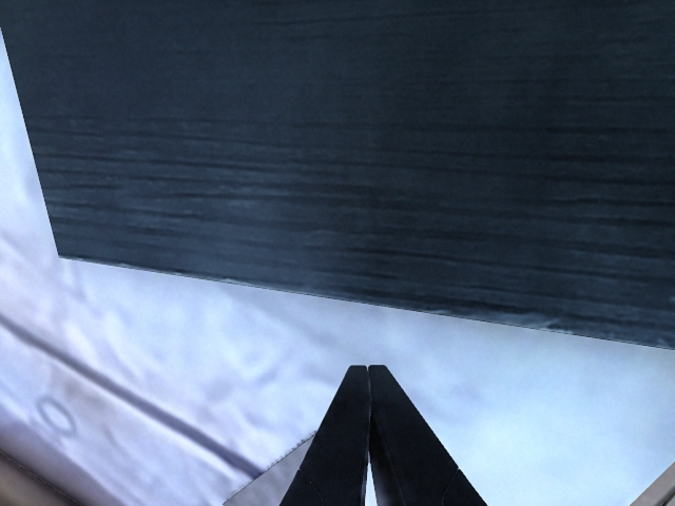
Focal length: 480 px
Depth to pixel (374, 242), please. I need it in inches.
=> I'd say 4.6 inches.
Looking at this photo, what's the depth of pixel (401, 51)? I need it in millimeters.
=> It's roughly 99 millimeters from the lens.
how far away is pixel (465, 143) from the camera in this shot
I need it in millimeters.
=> Roughly 102 millimeters from the viewpoint.
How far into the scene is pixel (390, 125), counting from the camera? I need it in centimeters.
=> 10.6 centimeters from the camera.
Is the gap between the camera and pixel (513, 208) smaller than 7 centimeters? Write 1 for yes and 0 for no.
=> 0
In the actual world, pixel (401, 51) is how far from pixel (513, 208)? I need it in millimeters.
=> ~41 millimeters
